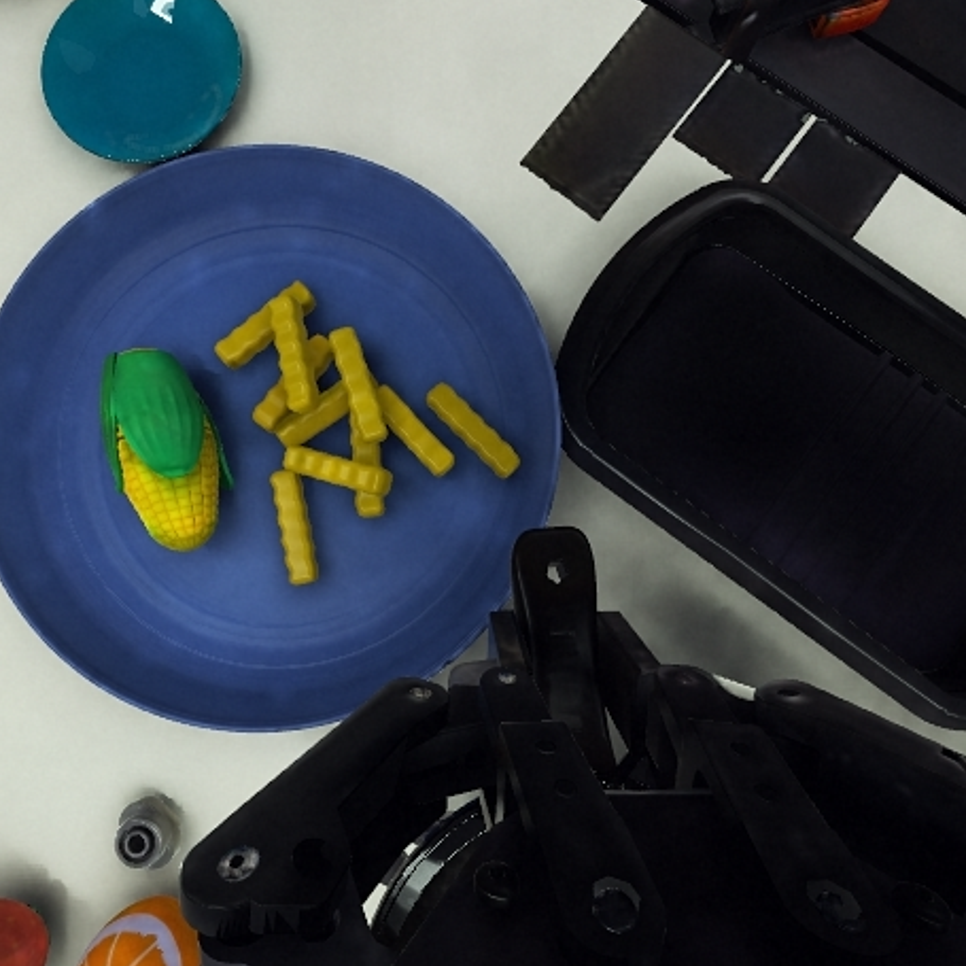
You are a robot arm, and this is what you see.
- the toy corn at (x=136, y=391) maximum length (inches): 3
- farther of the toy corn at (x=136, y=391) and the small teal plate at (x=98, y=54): small teal plate
